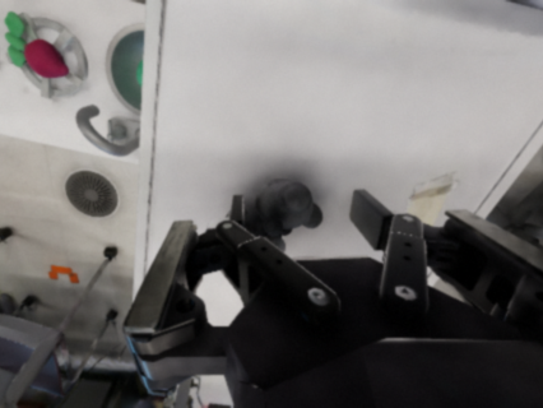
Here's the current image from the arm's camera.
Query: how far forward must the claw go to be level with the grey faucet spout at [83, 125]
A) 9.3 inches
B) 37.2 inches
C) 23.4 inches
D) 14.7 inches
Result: A
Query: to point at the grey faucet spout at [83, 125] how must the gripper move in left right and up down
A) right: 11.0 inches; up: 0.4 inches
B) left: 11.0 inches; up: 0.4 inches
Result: B
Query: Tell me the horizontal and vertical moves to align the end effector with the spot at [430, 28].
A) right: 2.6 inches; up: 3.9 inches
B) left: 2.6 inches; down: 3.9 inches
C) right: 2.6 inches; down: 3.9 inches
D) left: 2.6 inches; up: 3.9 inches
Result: A
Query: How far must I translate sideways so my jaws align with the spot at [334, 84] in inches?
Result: Right: 0.8 inches
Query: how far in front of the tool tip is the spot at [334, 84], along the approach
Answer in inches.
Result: 0.5 inches
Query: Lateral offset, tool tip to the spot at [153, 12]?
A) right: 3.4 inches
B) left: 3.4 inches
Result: B
